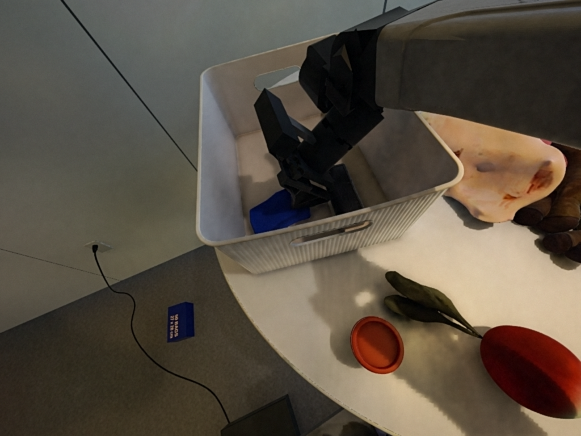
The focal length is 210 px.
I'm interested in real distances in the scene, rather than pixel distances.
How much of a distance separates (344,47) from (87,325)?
217.0 centimetres

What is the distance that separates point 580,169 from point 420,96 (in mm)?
372

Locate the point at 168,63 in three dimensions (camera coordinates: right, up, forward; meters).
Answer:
(-0.413, 0.522, 0.702)

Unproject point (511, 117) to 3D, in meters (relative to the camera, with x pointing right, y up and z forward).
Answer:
(0.122, 0.055, 0.114)

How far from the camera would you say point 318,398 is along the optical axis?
1106 mm

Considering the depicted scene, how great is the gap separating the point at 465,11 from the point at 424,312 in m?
0.304

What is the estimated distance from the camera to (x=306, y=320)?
31.1cm

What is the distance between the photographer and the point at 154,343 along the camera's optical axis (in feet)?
4.438

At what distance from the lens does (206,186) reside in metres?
0.273

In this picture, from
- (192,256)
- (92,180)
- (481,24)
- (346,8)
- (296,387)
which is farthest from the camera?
(192,256)

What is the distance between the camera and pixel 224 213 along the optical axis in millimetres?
312

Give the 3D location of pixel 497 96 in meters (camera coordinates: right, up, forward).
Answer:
(0.115, 0.067, 0.115)

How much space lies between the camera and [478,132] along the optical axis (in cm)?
31.7

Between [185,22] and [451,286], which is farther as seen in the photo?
[185,22]

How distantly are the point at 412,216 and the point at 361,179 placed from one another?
165mm

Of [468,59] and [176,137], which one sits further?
[176,137]

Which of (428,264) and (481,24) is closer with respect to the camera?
(481,24)

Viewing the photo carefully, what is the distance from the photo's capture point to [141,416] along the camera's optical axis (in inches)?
46.25

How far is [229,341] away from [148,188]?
1.009 meters

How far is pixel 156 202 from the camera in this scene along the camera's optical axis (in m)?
1.143

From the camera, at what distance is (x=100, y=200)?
1.005 m

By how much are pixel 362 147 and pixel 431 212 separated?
182mm

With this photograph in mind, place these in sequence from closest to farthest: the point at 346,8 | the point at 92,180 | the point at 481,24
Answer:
the point at 481,24 → the point at 346,8 → the point at 92,180
